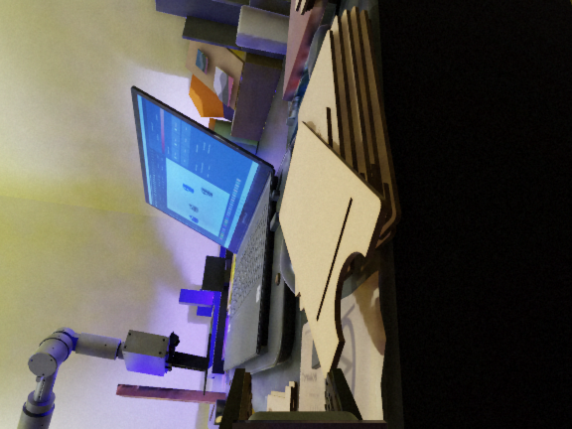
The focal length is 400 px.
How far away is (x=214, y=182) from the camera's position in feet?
2.132

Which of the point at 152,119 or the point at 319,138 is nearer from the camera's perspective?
the point at 319,138

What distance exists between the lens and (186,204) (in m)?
0.769

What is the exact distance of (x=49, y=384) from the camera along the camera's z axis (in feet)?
2.597

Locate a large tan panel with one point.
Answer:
(322, 240)

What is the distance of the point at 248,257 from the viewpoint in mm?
644

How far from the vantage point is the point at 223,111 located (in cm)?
98.1

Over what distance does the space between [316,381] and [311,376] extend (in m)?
0.018

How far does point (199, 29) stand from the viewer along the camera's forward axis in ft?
2.524

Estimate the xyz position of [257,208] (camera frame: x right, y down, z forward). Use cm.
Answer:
(-4.5, -1.0, 63.2)

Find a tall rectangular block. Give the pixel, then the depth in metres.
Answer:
(263,67), 0.784 metres

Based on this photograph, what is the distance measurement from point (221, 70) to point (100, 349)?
0.634m

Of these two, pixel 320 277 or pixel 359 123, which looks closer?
pixel 320 277

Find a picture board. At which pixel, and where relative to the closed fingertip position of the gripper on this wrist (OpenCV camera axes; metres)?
[217, 71], offset (-0.143, -0.375, 0.661)

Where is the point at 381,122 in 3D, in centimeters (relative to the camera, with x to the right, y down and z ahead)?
(5.8, -5.6, 24.4)

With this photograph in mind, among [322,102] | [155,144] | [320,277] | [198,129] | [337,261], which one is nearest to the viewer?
[337,261]

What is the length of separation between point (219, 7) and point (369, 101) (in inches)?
24.64

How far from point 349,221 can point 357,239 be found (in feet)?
0.048

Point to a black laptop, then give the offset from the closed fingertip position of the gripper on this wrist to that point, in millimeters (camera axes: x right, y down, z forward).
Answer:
(182, 173), offset (-178, -148, 507)

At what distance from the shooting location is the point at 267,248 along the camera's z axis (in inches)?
19.72

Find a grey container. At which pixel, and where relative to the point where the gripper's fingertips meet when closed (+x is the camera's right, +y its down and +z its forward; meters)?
(253, 30), offset (-0.054, -0.379, 0.484)

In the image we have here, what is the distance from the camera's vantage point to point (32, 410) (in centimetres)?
78.7
